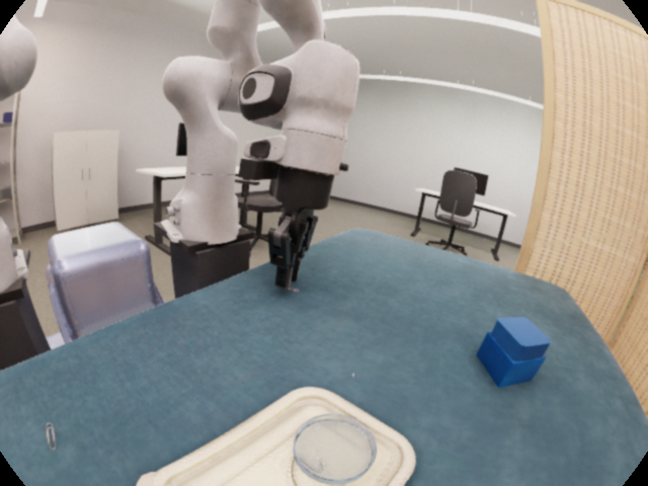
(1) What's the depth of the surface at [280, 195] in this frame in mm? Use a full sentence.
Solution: From where the picture was taken, the surface at [280, 195] is about 331 millimetres away.
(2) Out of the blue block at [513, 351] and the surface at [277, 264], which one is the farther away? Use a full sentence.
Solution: Comparing the blue block at [513, 351] with the surface at [277, 264], the object at greater depth is the surface at [277, 264].
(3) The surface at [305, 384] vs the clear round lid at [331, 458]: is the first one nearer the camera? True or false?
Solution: False
